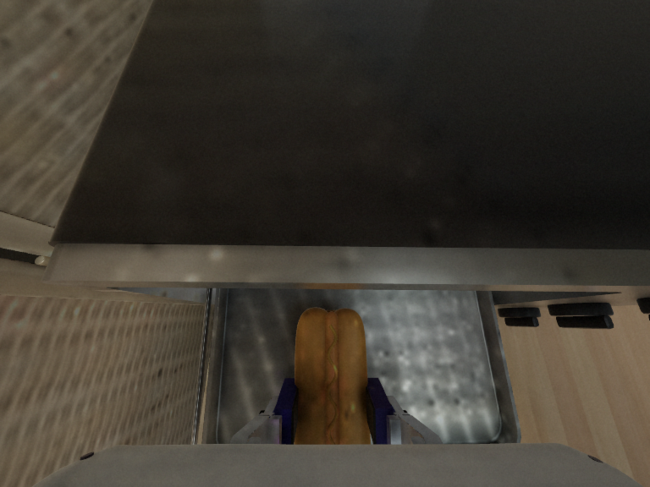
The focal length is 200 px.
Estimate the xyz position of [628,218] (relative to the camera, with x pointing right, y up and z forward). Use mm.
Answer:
(152, 12, 99)

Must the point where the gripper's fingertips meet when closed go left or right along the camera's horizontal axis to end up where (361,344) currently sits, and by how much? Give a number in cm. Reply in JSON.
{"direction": "right", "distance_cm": 2.1}

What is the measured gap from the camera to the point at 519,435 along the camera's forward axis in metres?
0.158

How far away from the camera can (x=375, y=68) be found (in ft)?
0.414

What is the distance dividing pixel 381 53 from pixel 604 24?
0.561 ft

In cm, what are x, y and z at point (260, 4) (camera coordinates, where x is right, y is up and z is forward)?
(-4.6, 17.1, 14.3)

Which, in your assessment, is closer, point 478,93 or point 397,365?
point 478,93

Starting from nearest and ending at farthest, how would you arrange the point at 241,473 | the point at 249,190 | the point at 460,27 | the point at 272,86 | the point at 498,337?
the point at 241,473
the point at 249,190
the point at 272,86
the point at 460,27
the point at 498,337

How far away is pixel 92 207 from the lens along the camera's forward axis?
9.5 cm

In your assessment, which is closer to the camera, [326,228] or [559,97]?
[326,228]

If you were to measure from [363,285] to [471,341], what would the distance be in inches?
6.50

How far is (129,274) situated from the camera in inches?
3.49

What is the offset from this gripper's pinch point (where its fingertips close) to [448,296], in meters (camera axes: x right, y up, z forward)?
(0.116, 0.056, 0.049)

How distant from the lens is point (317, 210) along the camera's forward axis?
97 millimetres

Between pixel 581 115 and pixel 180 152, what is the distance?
0.759 ft

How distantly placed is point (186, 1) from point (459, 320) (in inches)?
13.27

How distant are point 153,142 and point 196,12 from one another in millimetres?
112

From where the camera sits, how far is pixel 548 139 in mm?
113

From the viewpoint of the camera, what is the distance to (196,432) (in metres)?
0.165

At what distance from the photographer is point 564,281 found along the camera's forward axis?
3.55 inches

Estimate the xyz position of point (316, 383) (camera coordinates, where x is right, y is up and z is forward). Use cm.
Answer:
(-0.6, -9.3, 13.1)

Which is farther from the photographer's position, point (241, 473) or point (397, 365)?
point (397, 365)

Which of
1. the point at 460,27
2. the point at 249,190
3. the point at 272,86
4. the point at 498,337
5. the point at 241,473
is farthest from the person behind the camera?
the point at 498,337

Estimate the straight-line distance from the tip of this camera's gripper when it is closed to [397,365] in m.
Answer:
0.069

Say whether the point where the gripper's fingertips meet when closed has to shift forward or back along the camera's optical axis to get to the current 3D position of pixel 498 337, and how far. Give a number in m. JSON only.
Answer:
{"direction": "forward", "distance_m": 0.030}

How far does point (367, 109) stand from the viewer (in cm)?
11.6

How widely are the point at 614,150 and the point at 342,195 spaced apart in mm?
157
